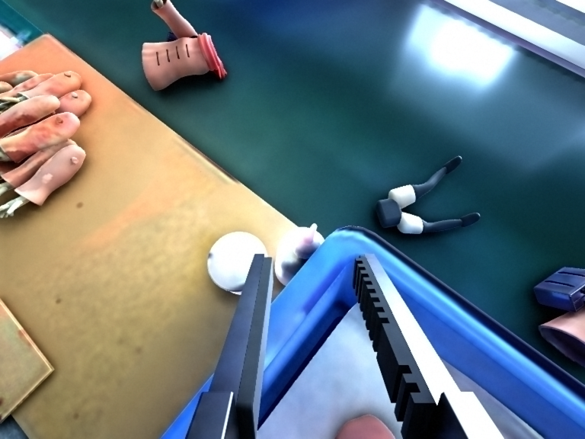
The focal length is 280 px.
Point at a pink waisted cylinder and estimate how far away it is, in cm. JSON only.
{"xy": [198, 57], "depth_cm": 29.2}
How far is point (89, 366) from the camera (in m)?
0.20
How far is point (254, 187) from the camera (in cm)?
27.9
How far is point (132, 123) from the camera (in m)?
0.28
